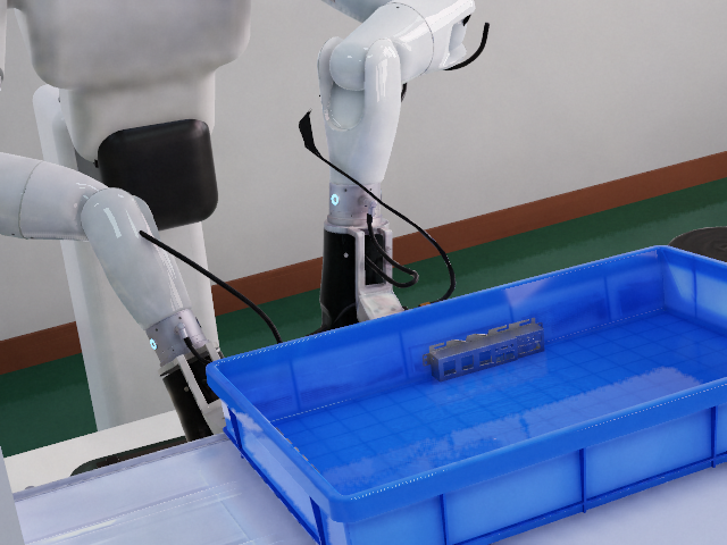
I want to know how far the blue plastic bin seen at (663, 338) is from the bracket seen at (535, 335). (in centimetres) Tell me briefly.

13 cm or so.

What's the camera's distance to the bracket seen at (535, 335) (centimetres)? Tell me briefly.

126 cm, roughly.

What distance separates the blue plastic bin seen at (663, 338) from the camera (centimetres)? Tell me briefly.

About 126 cm from the camera.

Depth reading at the surface at (701, 436) (centimetres)? Tell me briefly.

Somewhere near 97 cm.

the depth at the surface at (49, 219) (centimetres)? Tell me briefly.

137 cm or so.

Depth reading at the surface at (160, 82) (centimetres)? Tell me briefly.

Roughly 168 cm from the viewpoint.

Camera-to-surface at (75, 477) range (centimetres)? Tell me briefly.

About 112 cm.

